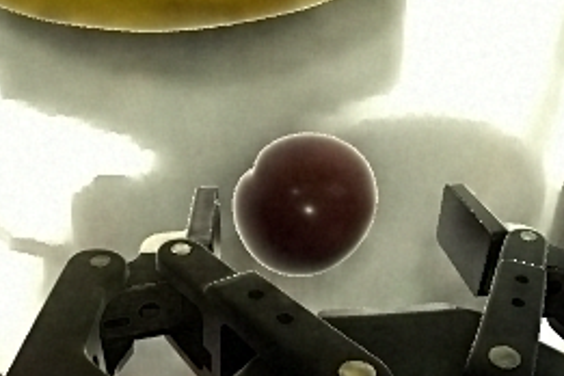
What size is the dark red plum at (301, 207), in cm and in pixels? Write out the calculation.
Real size: about 5.0 cm
Endpoints: (260, 263), (349, 145)
Size in the image = sqrt((349 - 260)^2 + (263 - 145)^2) = 148 px
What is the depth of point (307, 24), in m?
0.18
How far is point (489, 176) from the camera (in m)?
0.20
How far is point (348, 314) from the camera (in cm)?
9.7
